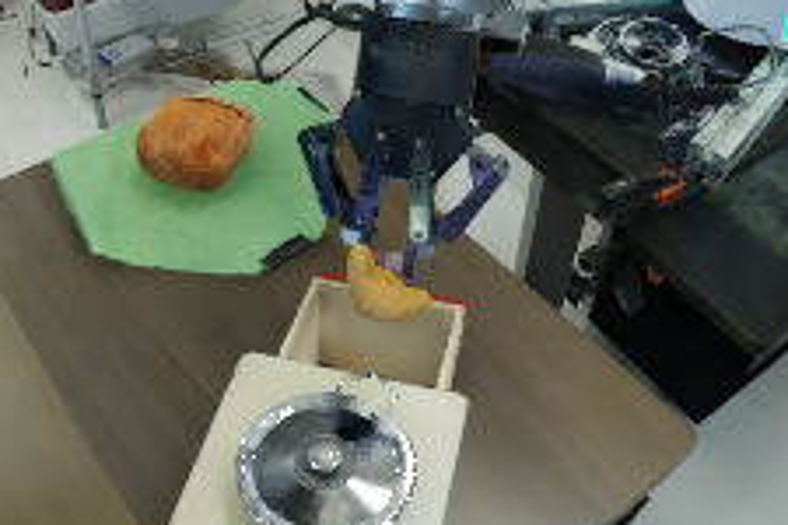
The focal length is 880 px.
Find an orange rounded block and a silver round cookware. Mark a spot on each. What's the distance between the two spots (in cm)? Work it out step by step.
Orange rounded block: at (190, 127), depth ≈ 82.3 cm
Silver round cookware: at (358, 449), depth ≈ 47.6 cm
Offset in the image plane ≈ 25.5 cm
Depth offset = 82.3 - 47.6 = 34.7 cm
Straight-line distance = √(offset in the image plane² + depth offset²) = √(25.5² + 34.7²) = 43.1 cm
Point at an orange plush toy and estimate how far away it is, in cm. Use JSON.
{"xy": [372, 281], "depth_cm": 54.0}
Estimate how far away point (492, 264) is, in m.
0.78
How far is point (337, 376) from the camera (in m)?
0.55
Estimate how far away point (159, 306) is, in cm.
74.4
